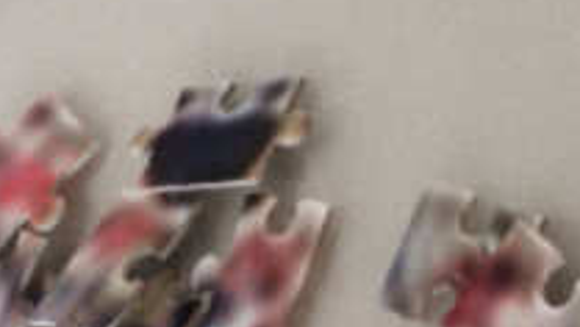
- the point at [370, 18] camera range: 0.563 metres
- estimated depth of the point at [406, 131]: 0.552 metres
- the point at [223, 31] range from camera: 0.582 metres
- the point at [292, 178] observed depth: 0.563 metres
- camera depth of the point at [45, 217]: 0.585 metres
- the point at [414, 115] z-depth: 0.552 metres
